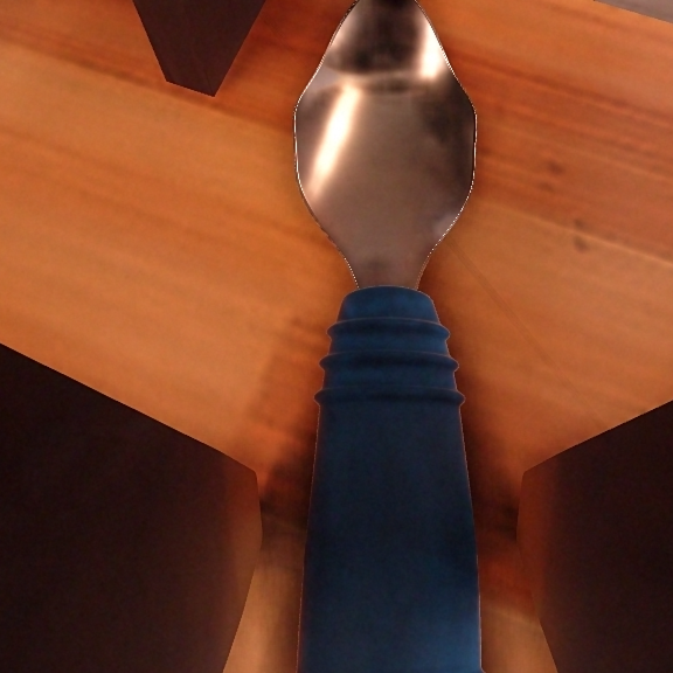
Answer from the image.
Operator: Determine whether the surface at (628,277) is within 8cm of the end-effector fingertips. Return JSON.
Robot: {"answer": true}
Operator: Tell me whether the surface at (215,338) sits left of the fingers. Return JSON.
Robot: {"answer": true}
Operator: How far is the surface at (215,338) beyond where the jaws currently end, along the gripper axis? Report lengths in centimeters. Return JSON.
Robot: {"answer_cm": 2}
